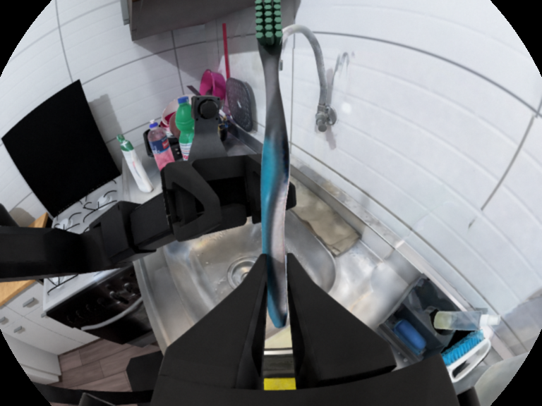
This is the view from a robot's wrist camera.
Operator: Give the depth of the black perforated panel at column 241, row 109 relative to the camera.
[A] 36.4 cm
[B] 104.0 cm
[C] 51.7 cm
[D] 73.3 cm
Robot: D
Operator: Between the tap spout at column 318, row 59 and the cream cleaner bottle at column 130, row 159, which is at greater depth?
[A] the cream cleaner bottle
[B] the tap spout
Robot: A
Operator: For pixel column 360, row 262 and the clear spray bottle at column 441, row 321, whose distance to the camera is larger?
[A] pixel column 360, row 262
[B] the clear spray bottle at column 441, row 321
Robot: A
Operator: From where the camera sits, does the beige folded cloth at column 332, row 221 lie nearer than pixel column 214, row 120?
[A] Yes
[B] No
Robot: B
Operator: depth check: pixel column 394, row 292 vs pixel column 178, row 162, which is farther
[A] pixel column 178, row 162
[B] pixel column 394, row 292
Robot: B
Operator: Estimate the distance between the camera and pixel column 99, row 244.
[A] 70.7 cm
[B] 46.9 cm
[C] 31.2 cm
Robot: C
Operator: Say the depth of pixel column 204, row 173.
[A] 17.4 cm
[B] 10.7 cm
[C] 28.5 cm
Robot: A
